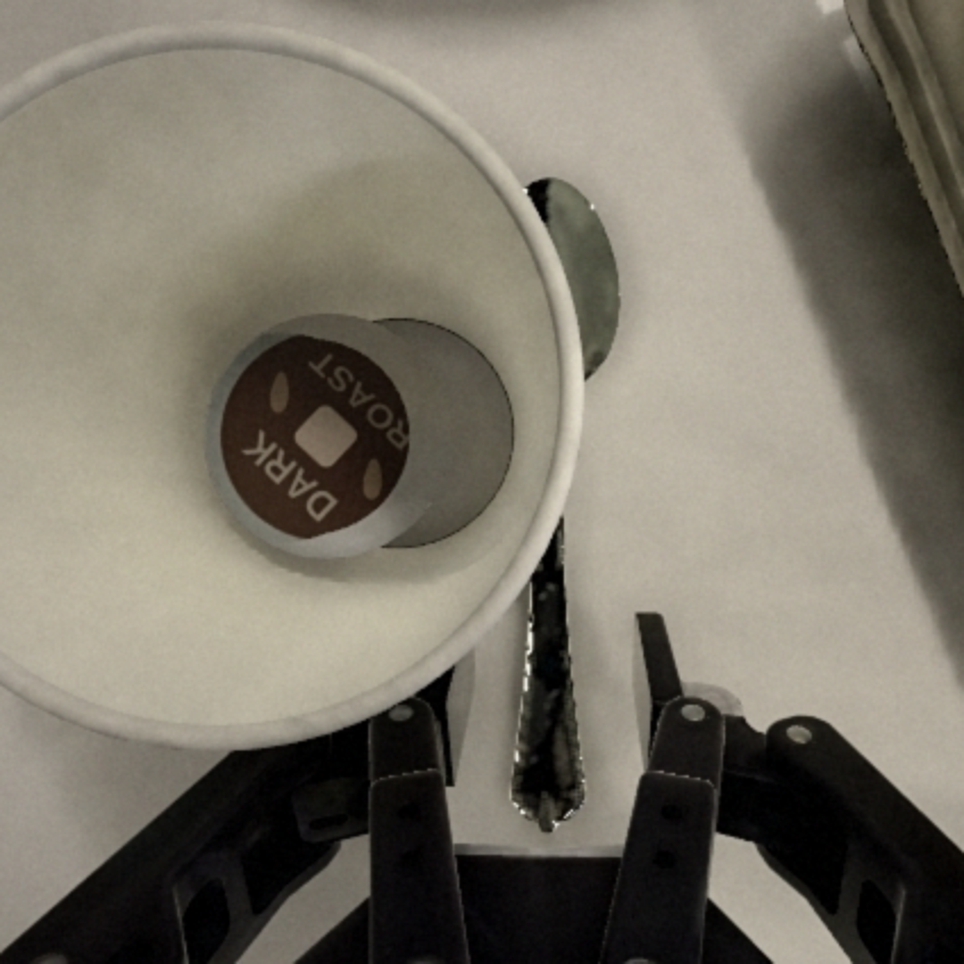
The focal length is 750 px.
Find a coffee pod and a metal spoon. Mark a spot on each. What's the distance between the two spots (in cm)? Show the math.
Coffee pod: pixel (353, 399), depth ≈ 15.3 cm
Metal spoon: pixel (539, 751), depth ≈ 20.3 cm
Gap across the image ≈ 9.7 cm
Depth gap = 20.3 − 15.3 = 5.0 cm
Straight-line distance = √(gap across the image² + depth gap²) = √(9.7² + 5.0²) = 10.9 cm
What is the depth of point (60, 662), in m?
0.095
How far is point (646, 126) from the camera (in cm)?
20.5
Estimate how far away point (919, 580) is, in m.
0.206
